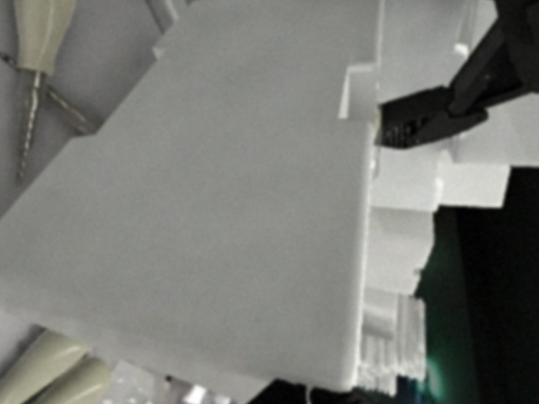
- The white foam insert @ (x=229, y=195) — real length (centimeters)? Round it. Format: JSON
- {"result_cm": 17}
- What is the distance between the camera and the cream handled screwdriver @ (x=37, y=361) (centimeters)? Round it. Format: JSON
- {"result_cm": 15}
